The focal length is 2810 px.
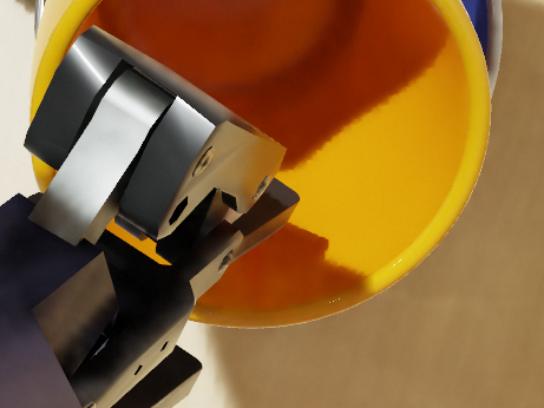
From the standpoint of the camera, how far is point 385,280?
53.5 cm

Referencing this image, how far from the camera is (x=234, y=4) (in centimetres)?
60.0

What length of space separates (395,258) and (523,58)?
147 millimetres

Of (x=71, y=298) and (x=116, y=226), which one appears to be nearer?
(x=71, y=298)

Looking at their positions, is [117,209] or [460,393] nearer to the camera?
[117,209]

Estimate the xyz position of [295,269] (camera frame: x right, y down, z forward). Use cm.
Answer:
(0.5, 1.3, 55.1)

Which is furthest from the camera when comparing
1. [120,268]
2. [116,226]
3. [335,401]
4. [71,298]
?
[335,401]

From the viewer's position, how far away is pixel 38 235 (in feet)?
1.425

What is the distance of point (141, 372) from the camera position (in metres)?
0.467

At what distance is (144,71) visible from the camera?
43.5 cm

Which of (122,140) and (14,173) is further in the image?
(14,173)

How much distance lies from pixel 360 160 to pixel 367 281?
4.5cm

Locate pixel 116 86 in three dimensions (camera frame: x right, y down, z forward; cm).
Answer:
(-2.4, -1.8, 43.4)

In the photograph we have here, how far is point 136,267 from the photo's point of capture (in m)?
0.475

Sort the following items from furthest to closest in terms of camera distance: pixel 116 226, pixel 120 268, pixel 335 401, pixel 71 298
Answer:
pixel 335 401 > pixel 116 226 > pixel 120 268 > pixel 71 298

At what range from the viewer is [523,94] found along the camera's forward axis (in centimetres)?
66.9

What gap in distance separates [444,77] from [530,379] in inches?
5.32

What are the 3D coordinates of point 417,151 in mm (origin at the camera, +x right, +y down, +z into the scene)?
(29, -10, 555)

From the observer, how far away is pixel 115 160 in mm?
434

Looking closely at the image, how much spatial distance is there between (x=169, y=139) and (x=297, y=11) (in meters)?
0.174

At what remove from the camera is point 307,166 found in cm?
58.4

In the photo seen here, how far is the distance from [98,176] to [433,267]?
23.9 cm
